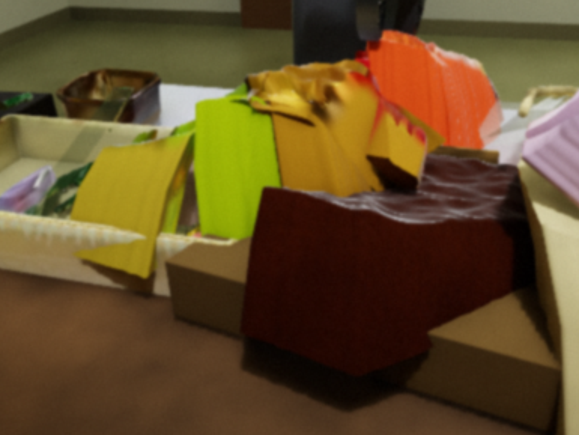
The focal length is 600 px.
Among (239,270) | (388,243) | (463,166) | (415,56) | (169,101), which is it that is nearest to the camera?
(388,243)

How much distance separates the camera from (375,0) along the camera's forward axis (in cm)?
66.2

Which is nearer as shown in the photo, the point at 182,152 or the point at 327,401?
the point at 327,401

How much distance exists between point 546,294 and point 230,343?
9.21 inches

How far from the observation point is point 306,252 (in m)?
0.391

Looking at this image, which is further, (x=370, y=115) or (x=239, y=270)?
(x=370, y=115)

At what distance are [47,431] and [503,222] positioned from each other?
350 millimetres

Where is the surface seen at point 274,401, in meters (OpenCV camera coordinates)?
(-0.011, 0.130, 0.424)

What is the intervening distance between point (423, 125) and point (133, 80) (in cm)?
49.2

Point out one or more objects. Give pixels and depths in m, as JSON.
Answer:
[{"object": "lilac craft flower", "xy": [21, 196], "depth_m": 0.595}]

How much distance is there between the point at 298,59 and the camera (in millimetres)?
1028

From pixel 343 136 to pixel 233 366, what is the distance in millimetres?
198

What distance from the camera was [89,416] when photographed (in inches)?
16.38

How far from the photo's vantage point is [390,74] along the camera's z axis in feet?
2.283

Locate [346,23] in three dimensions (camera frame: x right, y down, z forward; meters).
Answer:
(0.092, -0.312, 0.970)

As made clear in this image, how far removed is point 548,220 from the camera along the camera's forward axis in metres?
0.370

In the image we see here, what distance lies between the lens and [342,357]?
376 millimetres

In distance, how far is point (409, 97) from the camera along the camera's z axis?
2.230 ft
